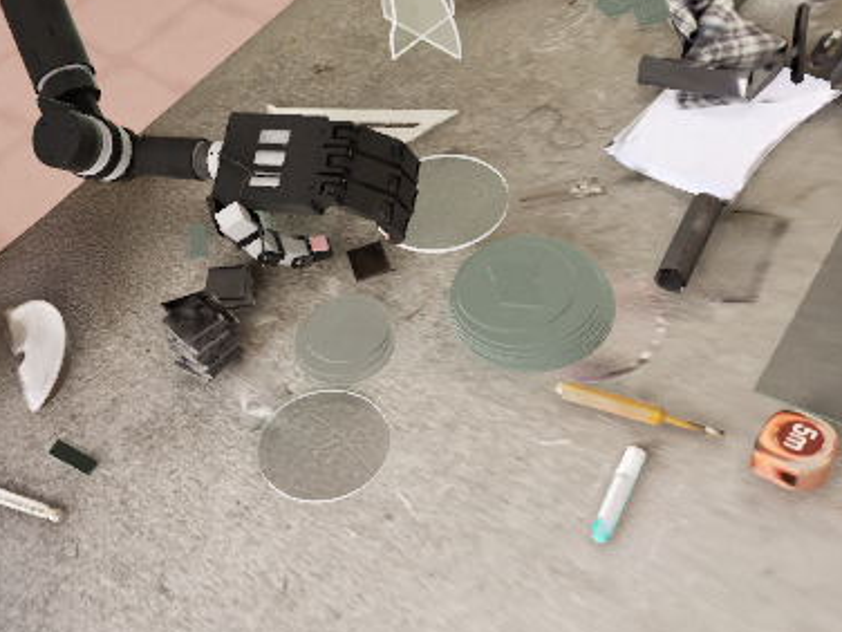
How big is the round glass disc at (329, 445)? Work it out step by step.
Actual size: about 14.7 cm
Opposite edges: (257, 445), (389, 445)
Apparent size = 389 - 257 = 132 px
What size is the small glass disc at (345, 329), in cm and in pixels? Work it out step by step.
Actual size: about 9.9 cm
Opposite edges: (305, 329), (389, 329)
Apparent size = 389 - 305 = 84 px
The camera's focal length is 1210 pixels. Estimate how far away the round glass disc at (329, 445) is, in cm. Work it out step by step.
Depth = focal length * actual size / apparent size = 1210 * 14.7 / 132 = 134.8 cm
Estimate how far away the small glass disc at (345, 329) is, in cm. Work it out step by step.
Depth = focal length * actual size / apparent size = 1210 * 9.9 / 84 = 142.6 cm
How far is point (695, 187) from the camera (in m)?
1.462
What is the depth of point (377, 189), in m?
1.367
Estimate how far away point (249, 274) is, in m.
1.470
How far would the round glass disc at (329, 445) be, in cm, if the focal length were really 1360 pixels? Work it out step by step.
Depth = focal length * actual size / apparent size = 1360 * 14.7 / 132 = 151.5 cm
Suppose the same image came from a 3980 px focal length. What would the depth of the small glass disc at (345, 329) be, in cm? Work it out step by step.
Depth = focal length * actual size / apparent size = 3980 * 9.9 / 84 = 469.1 cm
